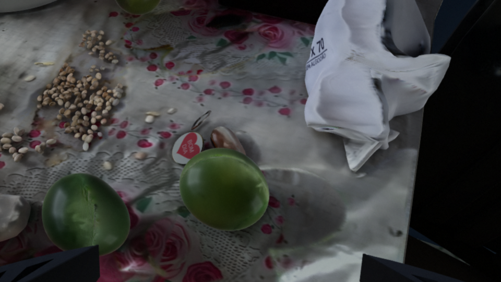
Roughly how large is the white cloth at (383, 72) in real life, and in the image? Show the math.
Actual size ≈ 16.3 cm
Endpoints: (322, 10), (419, 109)
Size in the image = √((419 − 322)² + (109 − 10)²) = 139 px
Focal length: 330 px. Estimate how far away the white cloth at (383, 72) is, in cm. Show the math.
Distance = focal length × actual size ÷ size in the image = 330 × 16.3 ÷ 139 = 38.7 cm
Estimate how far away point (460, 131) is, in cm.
49.8
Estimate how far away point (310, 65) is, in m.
0.392
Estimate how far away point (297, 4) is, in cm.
45.7
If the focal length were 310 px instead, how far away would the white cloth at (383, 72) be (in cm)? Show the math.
Distance = focal length × actual size ÷ size in the image = 310 × 16.3 ÷ 139 = 36.4 cm
